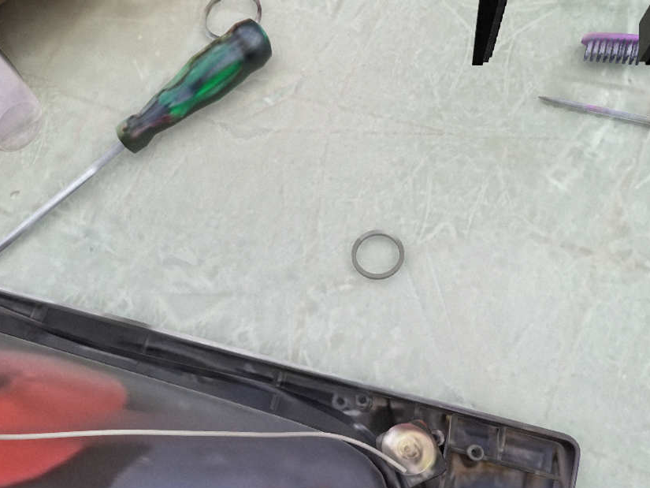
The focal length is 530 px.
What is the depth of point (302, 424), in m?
0.22
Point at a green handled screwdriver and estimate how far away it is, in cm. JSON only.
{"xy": [220, 76], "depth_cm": 34.5}
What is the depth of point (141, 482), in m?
0.18
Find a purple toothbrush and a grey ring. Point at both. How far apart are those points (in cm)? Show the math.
Purple toothbrush: pixel (592, 37), depth ≈ 30.7 cm
Grey ring: pixel (368, 233), depth ≈ 31.4 cm
Difference in the image plane ≈ 17.0 cm
Depth difference = 31.4 − 30.7 = 0.7 cm
Total distance = √(difference in the image plane² + depth difference²) = √(17.0² + 0.7²) = 17.0 cm
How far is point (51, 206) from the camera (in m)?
0.37
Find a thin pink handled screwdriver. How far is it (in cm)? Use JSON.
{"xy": [570, 104], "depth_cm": 30.7}
